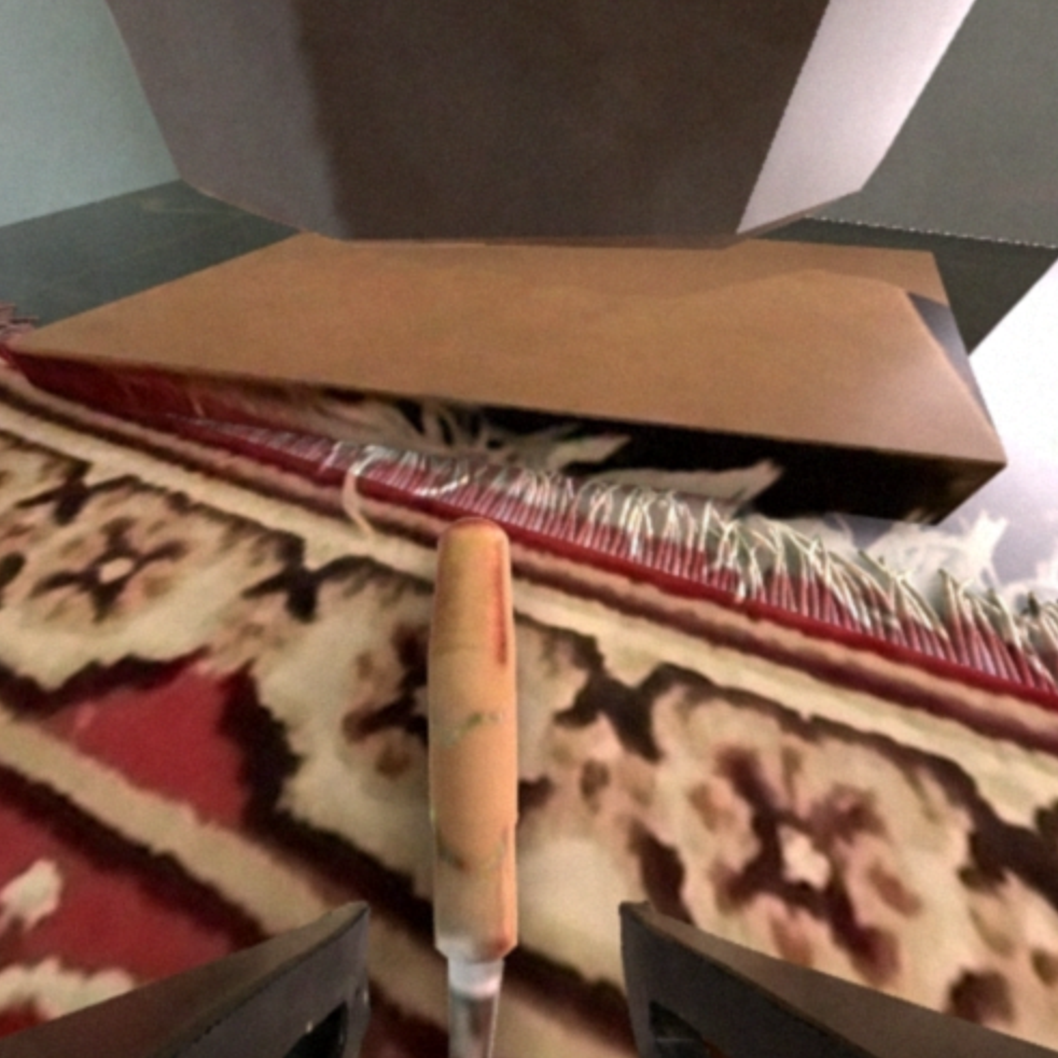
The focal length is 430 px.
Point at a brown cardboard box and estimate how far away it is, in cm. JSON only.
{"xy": [867, 373], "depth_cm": 20.4}
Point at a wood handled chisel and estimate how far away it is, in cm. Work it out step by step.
Position in the image: (483, 878)
Edges: (435, 895), (517, 895)
Apparent size = 517 - 435 = 82 px
Actual size: about 1.8 cm
Depth = focal length * actual size / apparent size = 430 * 1.8 / 82 = 9.4 cm
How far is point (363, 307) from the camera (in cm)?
24.9
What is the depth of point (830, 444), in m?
0.169
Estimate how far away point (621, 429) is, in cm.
18.0
